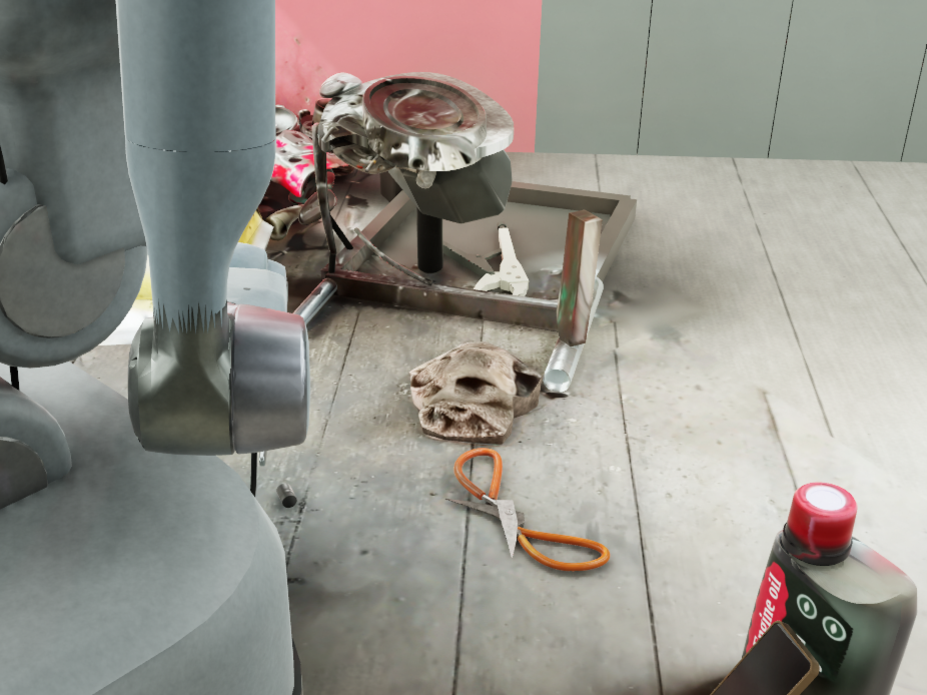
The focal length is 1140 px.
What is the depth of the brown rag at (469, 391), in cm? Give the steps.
Physical size ≈ 16.1 cm
Opposite edges: (410, 385), (538, 398)
Size in the image = sqrt((538 - 410)^2 + (398 - 385)^2) = 129 px
Depth = focal length * physical size / size in the image = 1140 * 16.1 / 129 = 142.3 cm
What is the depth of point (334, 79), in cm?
158.2
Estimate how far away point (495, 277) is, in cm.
171.7
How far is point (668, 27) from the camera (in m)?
2.10
